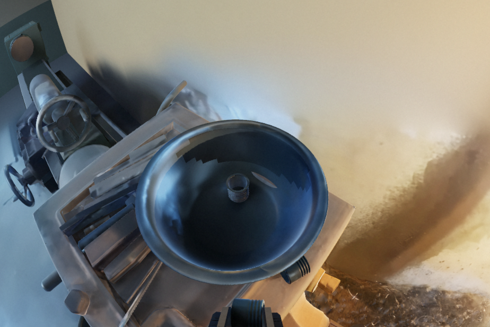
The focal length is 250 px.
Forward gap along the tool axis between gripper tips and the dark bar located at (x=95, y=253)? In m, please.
0.060
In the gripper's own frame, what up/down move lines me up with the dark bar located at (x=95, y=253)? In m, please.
up: 0.028
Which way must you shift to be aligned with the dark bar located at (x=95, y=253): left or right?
left
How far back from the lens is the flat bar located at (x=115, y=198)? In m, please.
0.293
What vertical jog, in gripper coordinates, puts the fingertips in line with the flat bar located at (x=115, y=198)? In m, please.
up: 0.091
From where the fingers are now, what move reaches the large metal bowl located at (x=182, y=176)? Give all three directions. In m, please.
left: 0.086 / up: 0.123 / forward: 0.128
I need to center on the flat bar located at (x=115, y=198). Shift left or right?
left
